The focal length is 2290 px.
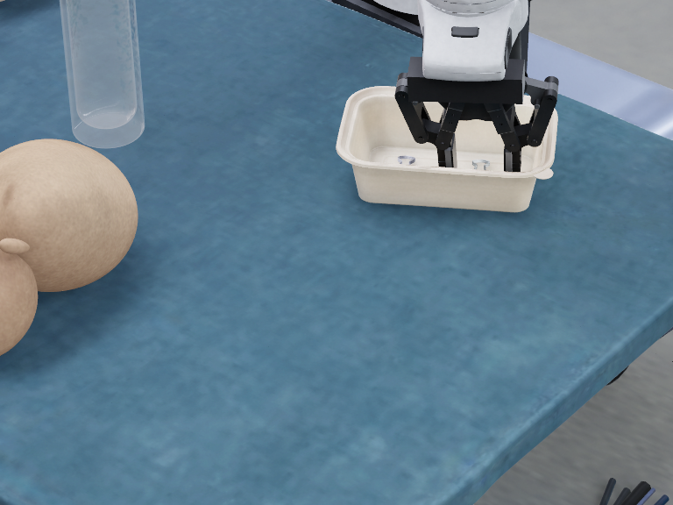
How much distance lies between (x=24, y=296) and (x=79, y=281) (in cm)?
7.6

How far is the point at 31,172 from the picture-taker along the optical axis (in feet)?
5.842

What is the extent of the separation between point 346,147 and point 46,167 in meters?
0.288

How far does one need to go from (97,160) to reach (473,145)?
36.5cm

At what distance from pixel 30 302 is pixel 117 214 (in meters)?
0.111

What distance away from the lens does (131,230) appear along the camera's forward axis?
185.8cm

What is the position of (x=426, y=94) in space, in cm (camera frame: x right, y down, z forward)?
(7.1, -12.4, 180.4)

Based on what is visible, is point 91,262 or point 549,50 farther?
point 549,50

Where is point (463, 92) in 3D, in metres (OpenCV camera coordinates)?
(0.099, -0.125, 1.797)

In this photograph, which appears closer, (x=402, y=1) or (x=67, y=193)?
(x=67, y=193)

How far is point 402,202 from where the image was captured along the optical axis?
1.964 metres

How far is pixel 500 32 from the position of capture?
177.6cm

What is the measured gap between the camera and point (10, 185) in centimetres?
177.6

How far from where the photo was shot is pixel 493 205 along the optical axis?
1953mm

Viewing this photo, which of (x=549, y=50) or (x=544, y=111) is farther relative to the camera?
(x=549, y=50)

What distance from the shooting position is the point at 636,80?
2807mm

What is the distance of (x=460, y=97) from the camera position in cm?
180.1
